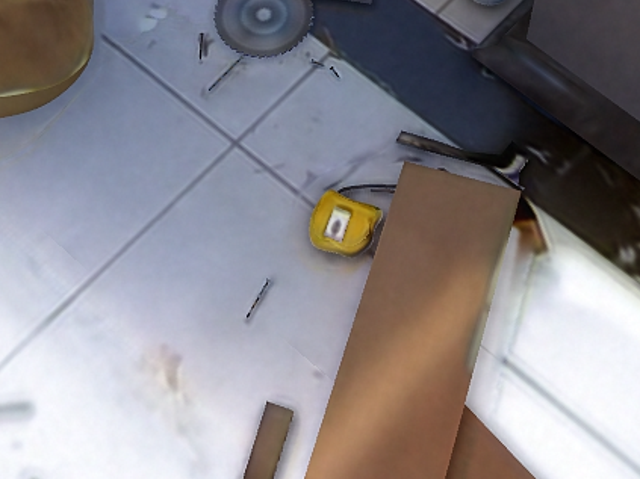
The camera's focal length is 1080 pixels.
What's the distance from my viewpoint to the silver saw blade seen at (x=248, y=3)? No need to be exact.
Answer: 133 centimetres.
What's the depth of the yellow tape measure seen at (x=327, y=224) in this frame? No need to be exact.
Answer: 119 centimetres.
Quick one: depth of the narrow brown strip seen at (x=271, y=446)? No need to be exact.
Answer: 111 centimetres.
